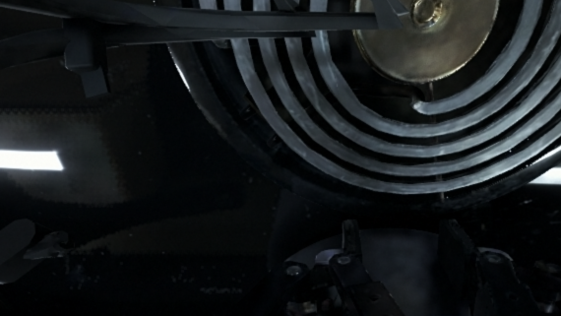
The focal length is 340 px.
Weighing the point at [493, 115] against the point at [214, 222] for camera distance, the nearer is the point at [493, 115].
The camera sees the point at [128, 4] at a depth of 8.7 cm.
The segment joining the point at [214, 222] and the point at [128, 4] has a length of 16.2 cm.
The point at [472, 300] sits 11.4 cm from the camera.
The distance from the camera to the point at [293, 102] comes out to 16.9 cm.
